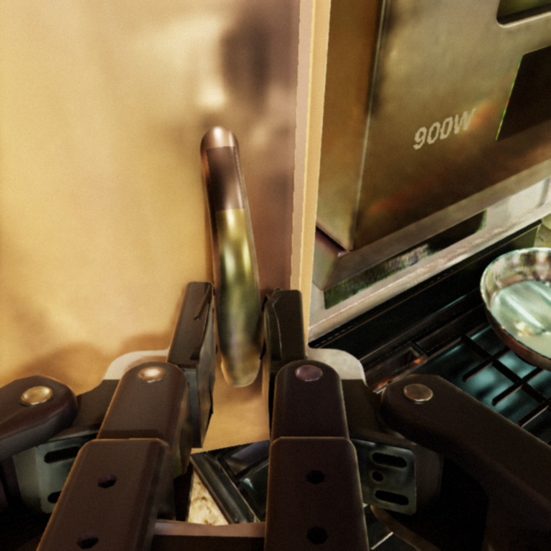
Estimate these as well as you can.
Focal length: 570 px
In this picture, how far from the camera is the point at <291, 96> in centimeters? 12.3 cm
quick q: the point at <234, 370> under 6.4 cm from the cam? no
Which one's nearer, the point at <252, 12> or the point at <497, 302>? the point at <252, 12>
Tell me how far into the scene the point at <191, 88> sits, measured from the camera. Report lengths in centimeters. 11.7 cm
